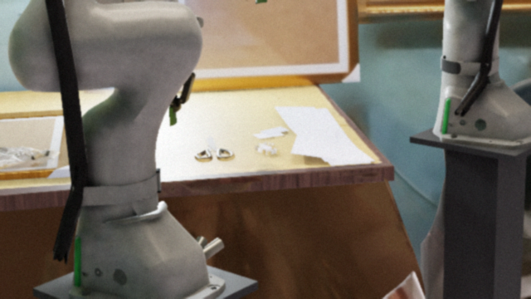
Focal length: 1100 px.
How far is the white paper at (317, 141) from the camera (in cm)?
220.0
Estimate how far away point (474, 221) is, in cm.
221.6
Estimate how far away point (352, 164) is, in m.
2.044
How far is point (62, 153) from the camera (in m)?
2.134
